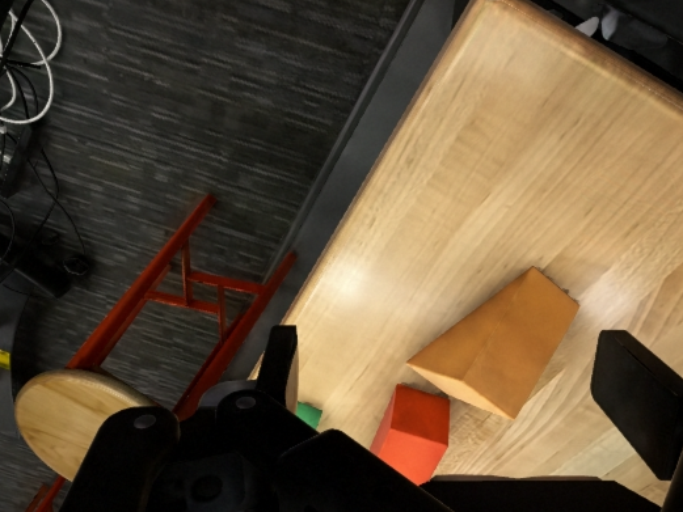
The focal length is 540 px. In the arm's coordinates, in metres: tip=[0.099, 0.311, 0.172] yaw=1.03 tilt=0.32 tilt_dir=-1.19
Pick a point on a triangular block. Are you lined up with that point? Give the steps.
Triangular block: pixel (494, 351)
Going straight down, the gripper lands at: (448, 176)
Error right in the image ≈ 0.034 m
Error up in the image ≈ -0.078 m
Image right, in the arm's axes = (cos(yaw), sin(yaw)) = (cos(1.03), sin(1.03)) = (0.515, 0.857)
Image up, in the arm's axes = (-sin(yaw), cos(yaw)) = (-0.857, 0.515)
Move = error right × image right + error up × image up = 0.034 × (0.515, 0.857) + (-0.078) × (-0.857, 0.515) = (0.084, -0.011) m
New position = tip + move = (0.099, 0.311) + (0.084, -0.011) = (0.183, 0.300) m
Distance to move = √(0.084² + (-0.011)²) = 0.085 m
Lined up (within 0.02 m)? 0.085 ≥ 0.02, so no
